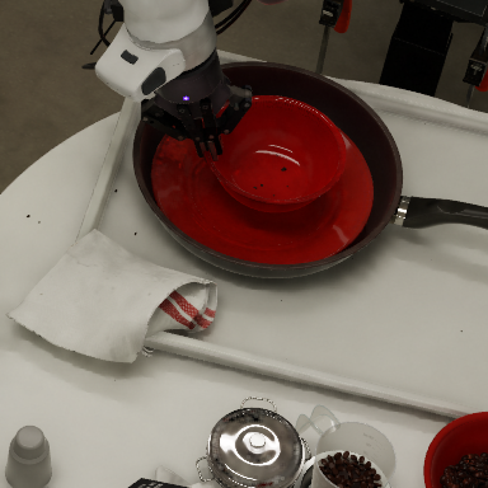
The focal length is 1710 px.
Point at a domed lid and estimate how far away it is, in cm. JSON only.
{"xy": [247, 445], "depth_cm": 172.4}
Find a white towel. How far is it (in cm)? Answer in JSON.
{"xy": [103, 311], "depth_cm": 179.1}
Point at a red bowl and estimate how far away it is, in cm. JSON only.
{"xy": [289, 145], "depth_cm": 199.3}
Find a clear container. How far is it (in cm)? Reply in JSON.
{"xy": [367, 446], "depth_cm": 174.1}
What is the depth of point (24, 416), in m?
1.764
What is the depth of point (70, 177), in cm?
196.8
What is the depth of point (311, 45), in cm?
317.1
